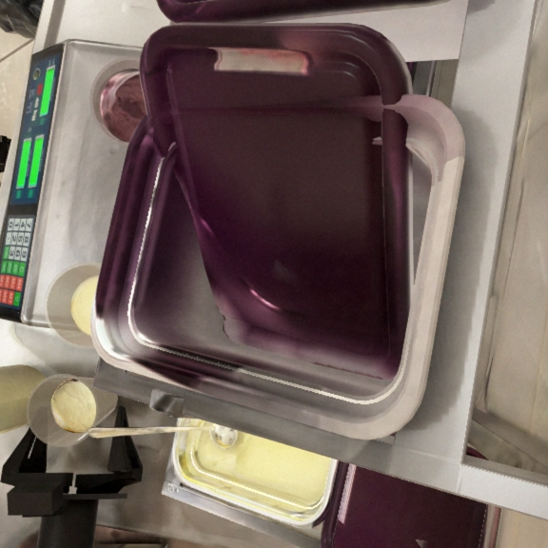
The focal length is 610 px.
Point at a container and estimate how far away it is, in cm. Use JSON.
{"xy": [258, 210], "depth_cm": 29.8}
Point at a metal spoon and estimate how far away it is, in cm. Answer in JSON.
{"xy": [225, 437], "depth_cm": 56.5}
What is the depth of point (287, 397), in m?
0.246
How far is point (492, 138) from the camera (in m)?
0.239
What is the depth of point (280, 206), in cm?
29.0
